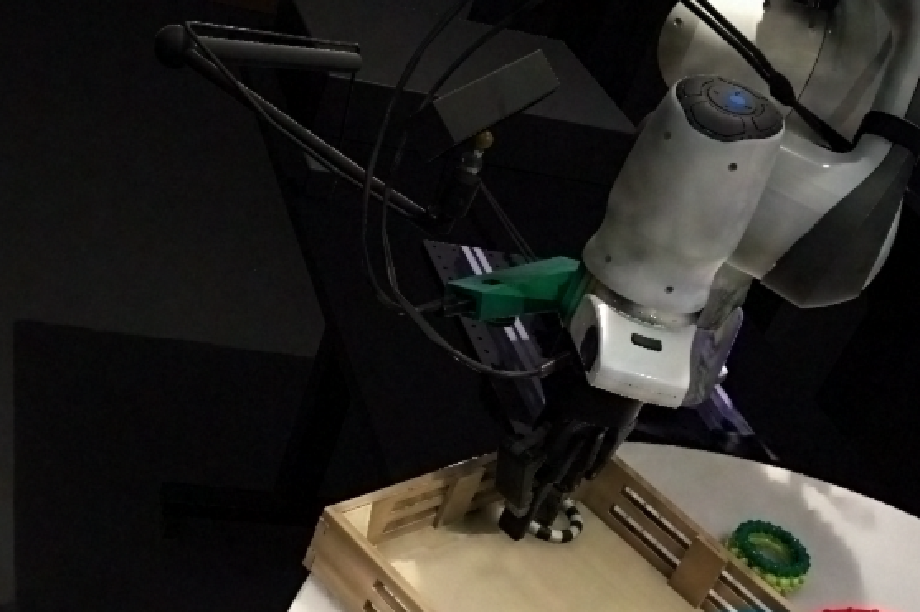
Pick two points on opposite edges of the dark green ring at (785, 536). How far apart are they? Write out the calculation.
Physical size ≈ 6.3 cm
Edge pixels: (738, 526), (806, 572)
Size in pixels = √((806 - 738)² + (572 - 526)²) = 82 px
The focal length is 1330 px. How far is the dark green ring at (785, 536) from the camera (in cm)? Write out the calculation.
Depth = focal length × physical size / size in pixels = 1330 × 6.3 / 82 = 102.2 cm
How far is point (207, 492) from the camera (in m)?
2.555
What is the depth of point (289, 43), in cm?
198.2
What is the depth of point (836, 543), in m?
1.153
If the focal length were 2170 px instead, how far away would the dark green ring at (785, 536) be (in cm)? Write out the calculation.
Depth = focal length × physical size / size in pixels = 2170 × 6.3 / 82 = 166.7 cm
